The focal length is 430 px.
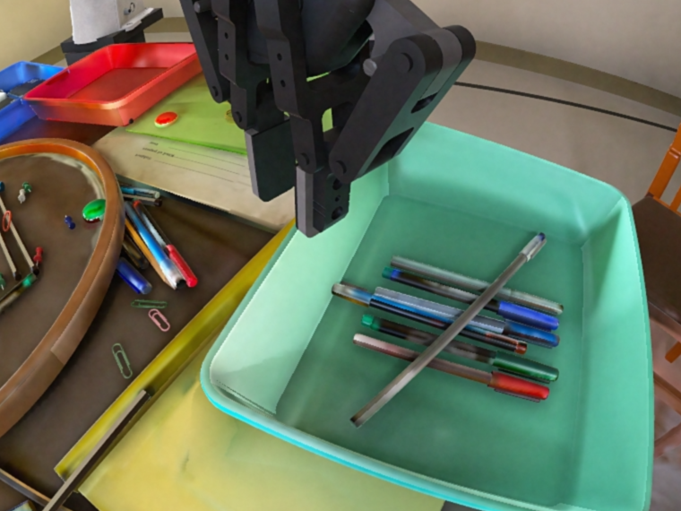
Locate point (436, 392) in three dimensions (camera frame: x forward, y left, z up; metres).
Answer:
(0.266, -0.062, -0.089)

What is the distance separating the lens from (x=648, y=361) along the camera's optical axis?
8.21 inches

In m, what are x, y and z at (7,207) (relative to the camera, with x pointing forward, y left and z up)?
(0.377, 0.369, 0.051)

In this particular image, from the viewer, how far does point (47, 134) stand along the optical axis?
514mm

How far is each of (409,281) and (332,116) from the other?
18.6cm

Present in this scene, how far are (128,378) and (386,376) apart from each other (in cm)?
18.3

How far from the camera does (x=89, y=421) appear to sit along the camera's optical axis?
251 millimetres

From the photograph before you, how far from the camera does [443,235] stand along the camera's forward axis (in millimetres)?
363

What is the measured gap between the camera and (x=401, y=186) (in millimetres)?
391

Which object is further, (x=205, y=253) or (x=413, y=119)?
(x=205, y=253)

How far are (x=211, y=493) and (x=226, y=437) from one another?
3.7 cm

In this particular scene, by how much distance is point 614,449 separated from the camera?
0.645 ft

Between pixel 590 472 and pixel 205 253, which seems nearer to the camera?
pixel 590 472

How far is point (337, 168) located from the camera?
5.37 inches

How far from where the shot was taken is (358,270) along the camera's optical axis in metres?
0.336

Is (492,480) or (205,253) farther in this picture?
(205,253)

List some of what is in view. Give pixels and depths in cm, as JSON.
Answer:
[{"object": "long pen", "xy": [375, 402], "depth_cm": 24.3}, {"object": "red bin", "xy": [105, 79], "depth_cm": 61.9}]
